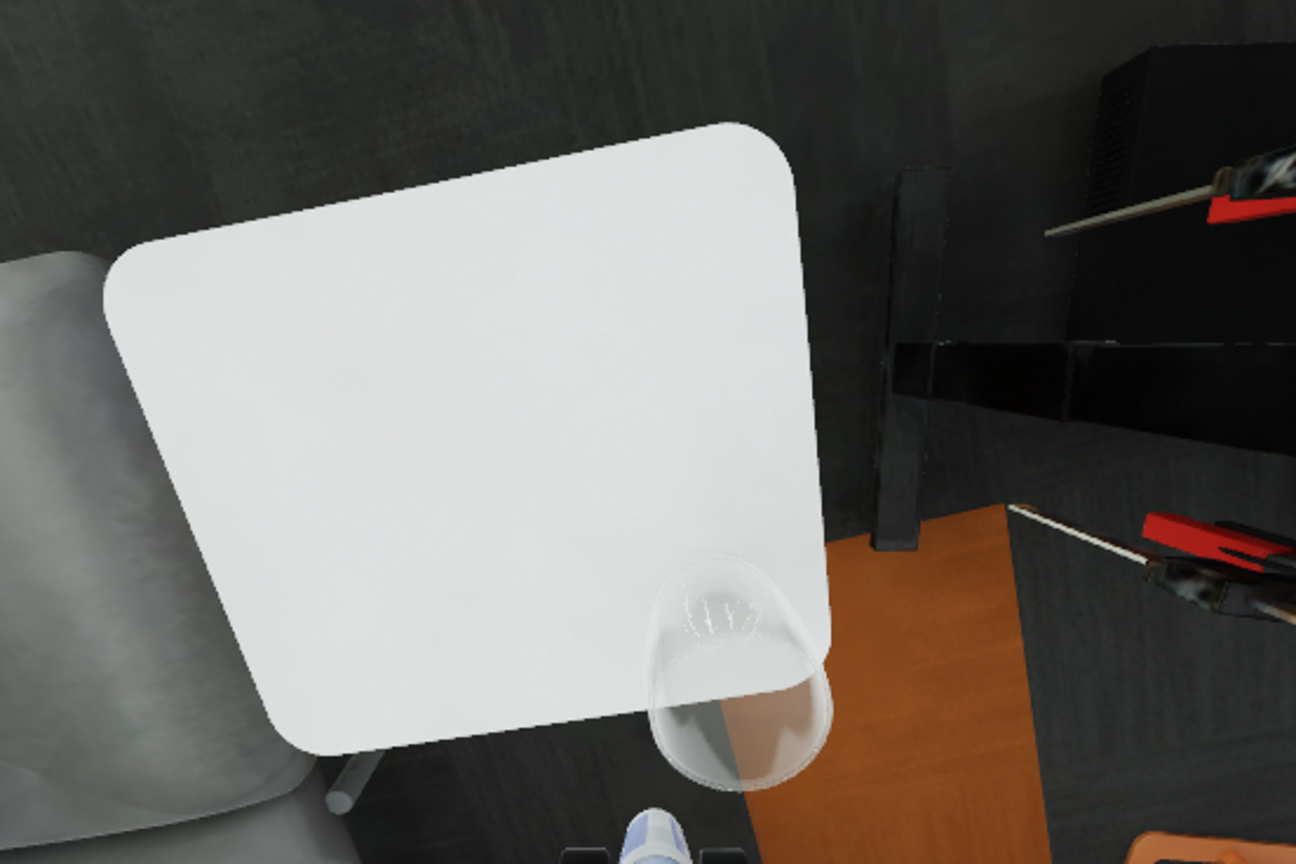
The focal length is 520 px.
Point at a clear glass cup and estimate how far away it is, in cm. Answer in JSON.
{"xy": [740, 663], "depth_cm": 32.4}
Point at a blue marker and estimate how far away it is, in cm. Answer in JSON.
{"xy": [660, 846], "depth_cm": 9.6}
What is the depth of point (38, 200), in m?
0.897
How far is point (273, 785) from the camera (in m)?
0.639
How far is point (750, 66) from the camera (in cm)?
83.4
